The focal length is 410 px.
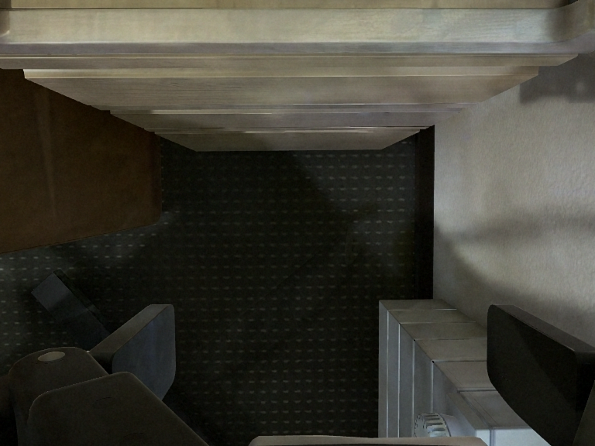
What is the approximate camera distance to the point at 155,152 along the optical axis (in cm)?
81.3

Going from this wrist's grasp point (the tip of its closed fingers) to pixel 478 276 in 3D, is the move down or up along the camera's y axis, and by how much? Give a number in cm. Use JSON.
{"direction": "down", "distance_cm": 5.1}

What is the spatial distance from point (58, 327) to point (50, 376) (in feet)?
3.416

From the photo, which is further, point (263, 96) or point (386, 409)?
point (386, 409)

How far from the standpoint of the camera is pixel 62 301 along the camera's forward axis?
2.848 feet

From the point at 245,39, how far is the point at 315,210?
0.700m

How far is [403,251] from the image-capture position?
93.3cm

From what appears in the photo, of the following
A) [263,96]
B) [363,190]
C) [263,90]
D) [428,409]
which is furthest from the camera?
[363,190]

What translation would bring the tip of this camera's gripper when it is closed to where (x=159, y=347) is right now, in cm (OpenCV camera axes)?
(-4.3, -0.2, -2.7)

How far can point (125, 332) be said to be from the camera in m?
0.087

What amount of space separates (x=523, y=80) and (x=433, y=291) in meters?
0.575

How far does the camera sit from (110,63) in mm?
267

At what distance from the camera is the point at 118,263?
92.9 centimetres

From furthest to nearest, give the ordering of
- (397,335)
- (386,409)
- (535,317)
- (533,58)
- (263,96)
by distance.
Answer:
(386,409), (397,335), (263,96), (533,58), (535,317)

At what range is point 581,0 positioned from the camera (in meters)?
0.223

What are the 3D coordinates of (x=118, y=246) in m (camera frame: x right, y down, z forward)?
(-0.409, 0.054, 0.926)

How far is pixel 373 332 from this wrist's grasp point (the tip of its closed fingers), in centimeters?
86.5

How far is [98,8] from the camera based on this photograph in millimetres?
231

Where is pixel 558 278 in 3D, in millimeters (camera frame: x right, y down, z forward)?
(284, 60, 442)

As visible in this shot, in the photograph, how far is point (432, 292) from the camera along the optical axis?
0.829 m

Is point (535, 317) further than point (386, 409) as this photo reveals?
No

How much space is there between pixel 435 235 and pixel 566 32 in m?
0.604

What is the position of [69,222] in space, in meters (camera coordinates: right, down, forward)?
(-0.281, 0.000, 0.500)

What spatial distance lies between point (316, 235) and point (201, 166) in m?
0.304

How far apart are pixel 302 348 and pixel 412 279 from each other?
0.991ft

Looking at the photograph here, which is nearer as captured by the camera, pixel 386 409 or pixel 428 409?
pixel 428 409

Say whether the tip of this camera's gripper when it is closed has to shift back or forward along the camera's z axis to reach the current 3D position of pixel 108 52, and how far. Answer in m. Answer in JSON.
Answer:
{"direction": "forward", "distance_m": 0.120}
